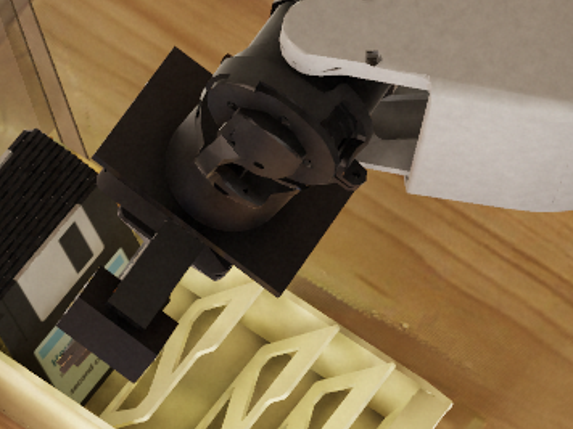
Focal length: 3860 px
Prompt: Which lies at the greater depth: the surface at (535, 171) or the black floppy disk at (26, 143)? Answer in a sentence.
Response: It's the black floppy disk at (26, 143).

Prompt: Which lies at the greater depth: the surface at (279, 318) or the surface at (478, 126)? Answer in a sentence.
Response: It's the surface at (279, 318).

Prompt: I'd like the distance from the camera to the surface at (132, 212). Answer in meters. No need to be exact. Answer in a sentence.
Response: That's 1.7 m.

Prompt: Give an estimate of the distance between the black floppy disk at (26, 143) and the surface at (132, 212). Answer in meters. No need to be exact. Tell me briefly.
Response: ~0.2 m

Prompt: Any idea how far the surface at (535, 171) is from the surface at (279, 318)? Answer in meters. No need to be exact. Answer in a sentence.
Response: I get 0.4 m.

Prompt: What's the depth of the surface at (41, 203) in this frame? Answer in meters. No need to be exact. Answer in a sentence.
Response: Its depth is about 1.9 m.

